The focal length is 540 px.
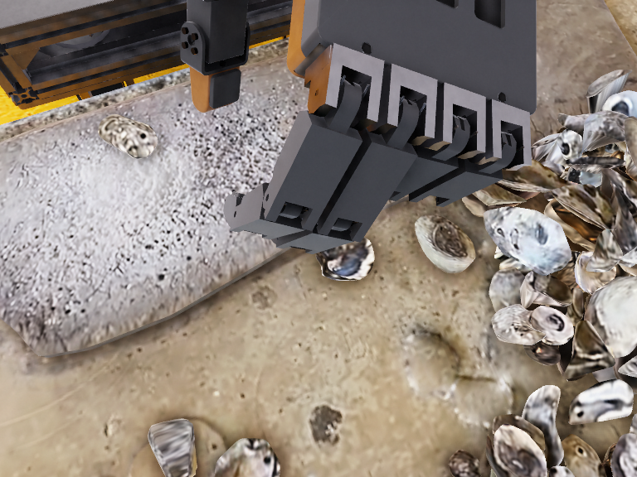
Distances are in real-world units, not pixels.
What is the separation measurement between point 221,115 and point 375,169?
0.23 metres

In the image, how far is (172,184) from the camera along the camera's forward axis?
1.380ft

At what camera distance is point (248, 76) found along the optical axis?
17.78 inches

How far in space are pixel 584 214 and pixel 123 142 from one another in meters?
0.37

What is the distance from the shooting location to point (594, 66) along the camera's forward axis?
0.51 m

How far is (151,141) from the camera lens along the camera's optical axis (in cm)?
41.6

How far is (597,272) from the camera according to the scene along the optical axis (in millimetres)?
434

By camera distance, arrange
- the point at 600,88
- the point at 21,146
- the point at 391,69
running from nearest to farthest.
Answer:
the point at 391,69, the point at 21,146, the point at 600,88

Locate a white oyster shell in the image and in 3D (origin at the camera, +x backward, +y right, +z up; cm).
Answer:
[512,224], at (-42.0, 15.1, 1.1)

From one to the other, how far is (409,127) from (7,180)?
320mm

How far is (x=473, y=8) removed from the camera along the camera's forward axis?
264 millimetres

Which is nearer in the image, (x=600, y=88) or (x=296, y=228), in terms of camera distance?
(x=296, y=228)

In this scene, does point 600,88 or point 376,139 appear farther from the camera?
point 600,88

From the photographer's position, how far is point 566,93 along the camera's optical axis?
493mm

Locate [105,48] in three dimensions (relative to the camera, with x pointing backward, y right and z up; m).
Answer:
(-0.637, -0.253, 0.226)

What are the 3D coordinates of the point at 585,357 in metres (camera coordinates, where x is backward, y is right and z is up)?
(-0.402, 0.199, -0.089)

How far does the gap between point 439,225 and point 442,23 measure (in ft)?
0.71

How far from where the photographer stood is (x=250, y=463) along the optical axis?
378 millimetres
